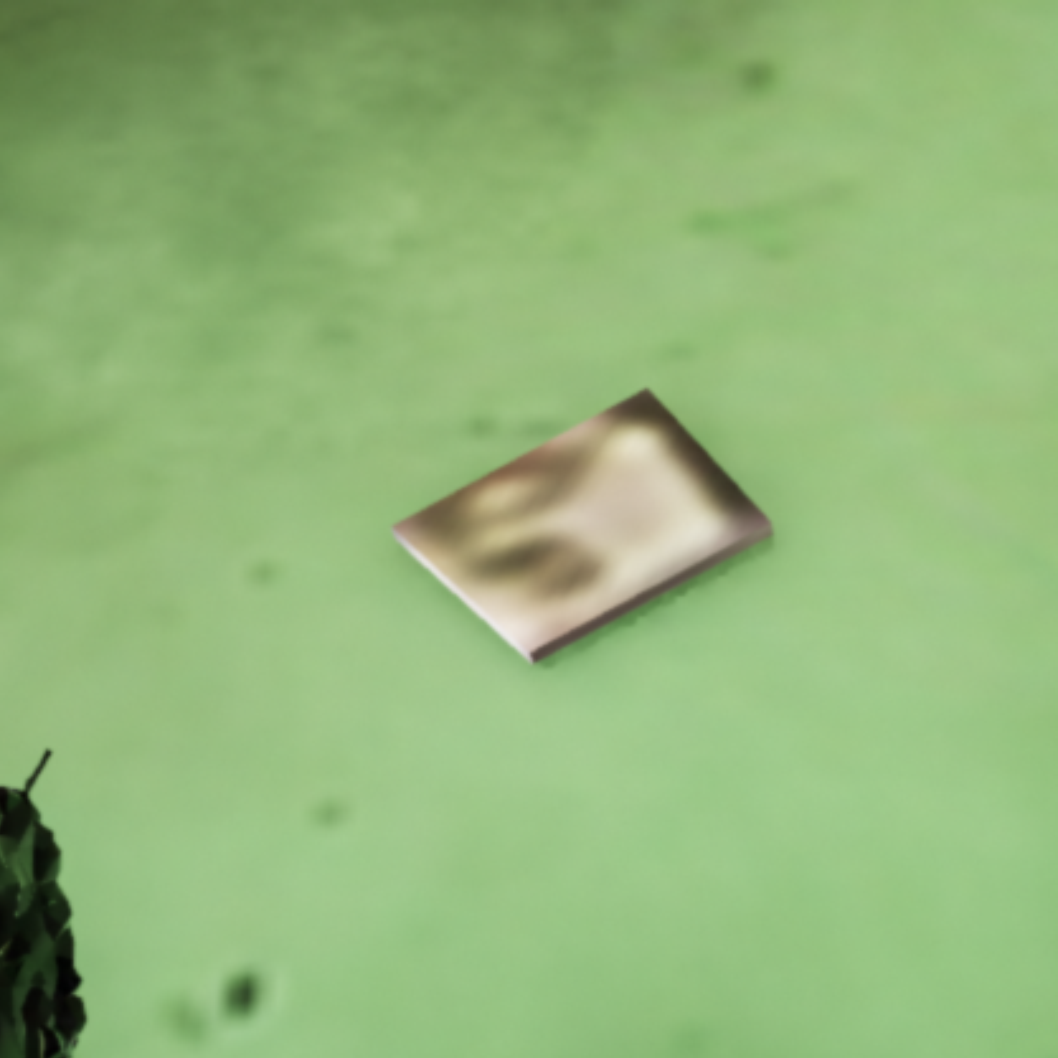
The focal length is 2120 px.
Operator: Does the small rectangular plate measure less than 10 mm from side to side?
Robot: No.
